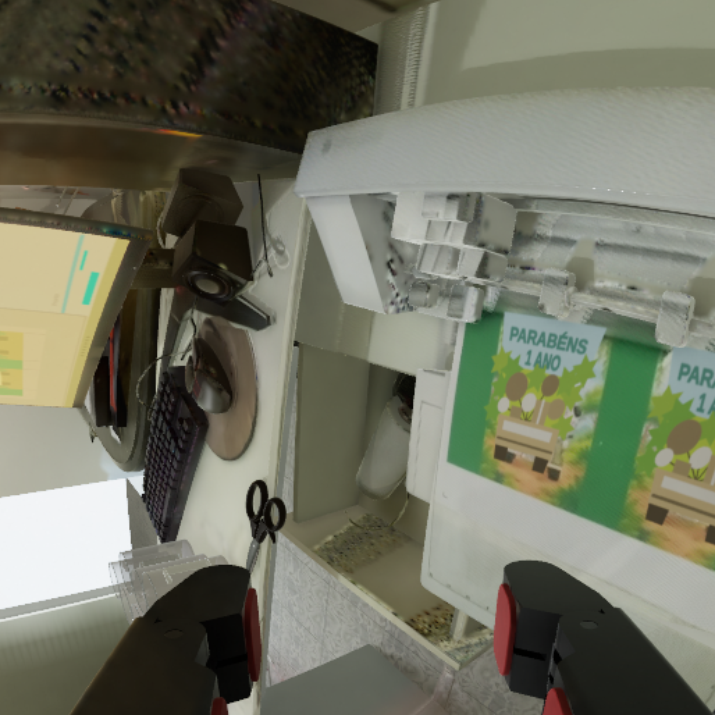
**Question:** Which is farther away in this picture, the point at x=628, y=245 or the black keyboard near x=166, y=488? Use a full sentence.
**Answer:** Between the point at x=628, y=245 and the black keyboard near x=166, y=488, the greater distance from the camera belongs to the black keyboard near x=166, y=488.

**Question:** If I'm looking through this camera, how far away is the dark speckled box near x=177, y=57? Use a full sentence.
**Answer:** The dark speckled box near x=177, y=57 sits 40 centimetres from the camera.

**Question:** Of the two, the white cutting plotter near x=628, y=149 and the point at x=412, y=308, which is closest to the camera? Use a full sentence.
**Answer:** In the depth comparison of the white cutting plotter near x=628, y=149 and the point at x=412, y=308, the closer one is the white cutting plotter near x=628, y=149.

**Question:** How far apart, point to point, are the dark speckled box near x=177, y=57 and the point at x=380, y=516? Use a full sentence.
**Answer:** Measured in 3D, the distance from the dark speckled box near x=177, y=57 to the point at x=380, y=516 is 73 centimetres.

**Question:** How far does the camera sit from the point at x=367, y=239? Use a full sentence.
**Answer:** Along the camera's viewing axis, the point at x=367, y=239 is 44 centimetres out.

